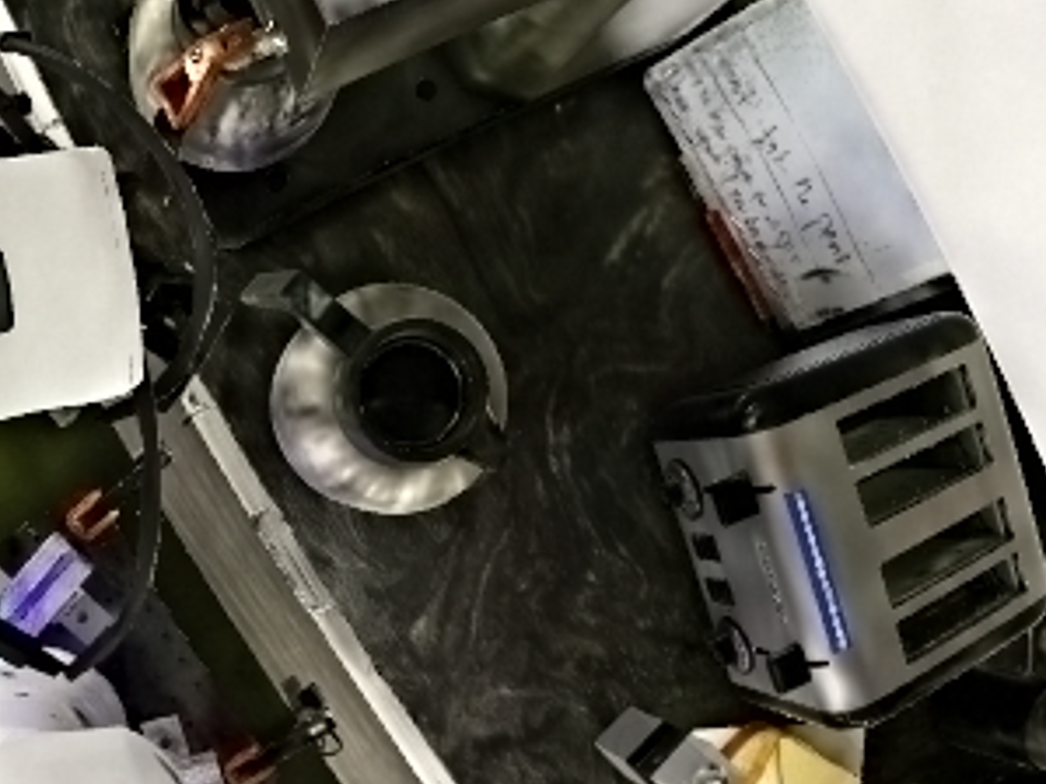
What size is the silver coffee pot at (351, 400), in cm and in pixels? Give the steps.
Physical size ~ 16.8 cm
Edge pixels: (270, 409), (499, 354)
Apparent size = sqrt((499 - 270)**2 + (409 - 354)**2) = 236 px
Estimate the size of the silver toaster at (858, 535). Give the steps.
Physical size ~ 28.4 cm
Edge pixels: (799, 353), (913, 703)
Apparent size = sqrt((913 - 799)**2 + (703 - 353)**2) = 368 px
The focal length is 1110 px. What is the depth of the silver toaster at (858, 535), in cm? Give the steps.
Depth = focal length * physical size / apparent size = 1110 * 28.4 / 368 = 85.7 cm
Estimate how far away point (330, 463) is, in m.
0.733
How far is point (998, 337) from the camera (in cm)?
50.0
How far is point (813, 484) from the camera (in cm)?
77.4
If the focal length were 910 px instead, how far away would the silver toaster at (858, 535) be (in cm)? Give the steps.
Depth = focal length * physical size / apparent size = 910 * 28.4 / 368 = 70.2 cm
